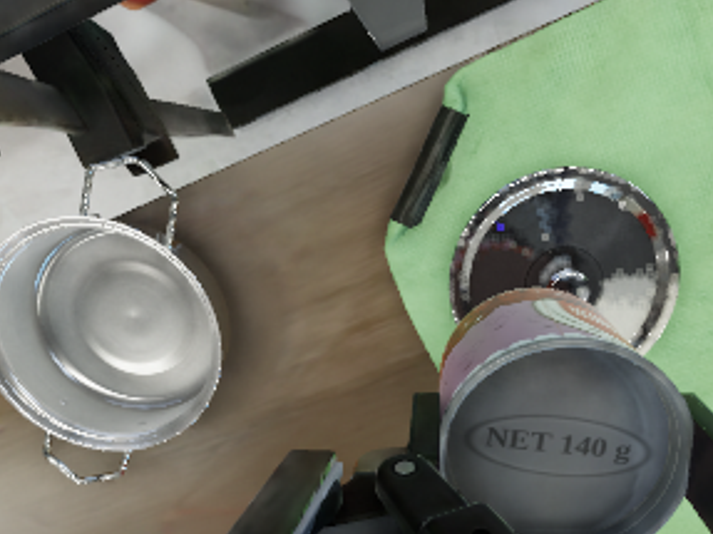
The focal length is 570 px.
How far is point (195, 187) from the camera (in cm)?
24.1
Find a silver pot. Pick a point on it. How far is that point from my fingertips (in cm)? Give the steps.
Where the fingertips would meet: at (548, 413), depth ≈ 16.8 cm
Silver pot: at (115, 301), depth ≈ 25.5 cm
Forward = object depth − fingertip depth = 25.5 − 16.8 = 8.7 cm
Right of the fingertips ≈ -17.4 cm
Down from the fingertips ≈ -3.5 cm
Distance = √(forward² + right² + down²) = √(8.7² + (-17.4)² + (-3.5)²) = 19.8 cm
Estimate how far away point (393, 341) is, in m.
0.260
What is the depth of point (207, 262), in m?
0.250
